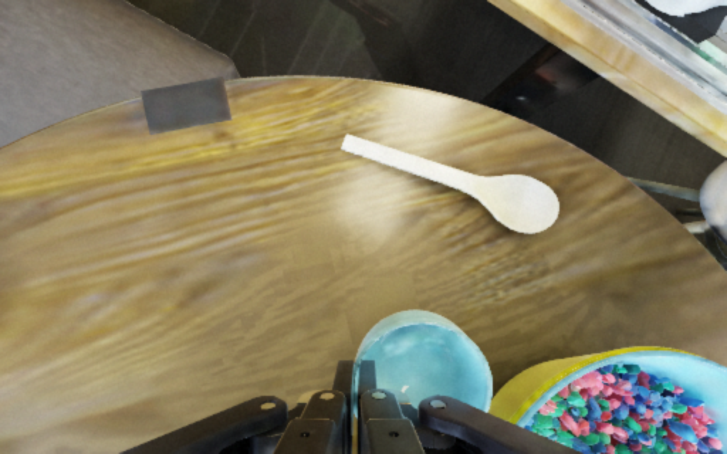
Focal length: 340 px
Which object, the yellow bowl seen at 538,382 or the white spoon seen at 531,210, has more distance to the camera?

the white spoon

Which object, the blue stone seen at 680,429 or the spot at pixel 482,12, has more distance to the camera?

the spot at pixel 482,12

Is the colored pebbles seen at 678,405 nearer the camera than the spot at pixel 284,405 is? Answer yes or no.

no

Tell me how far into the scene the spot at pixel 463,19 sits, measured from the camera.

about 133.5 cm

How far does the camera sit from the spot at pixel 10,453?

about 19.9 cm

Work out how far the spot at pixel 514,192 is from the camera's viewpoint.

about 22.9 cm

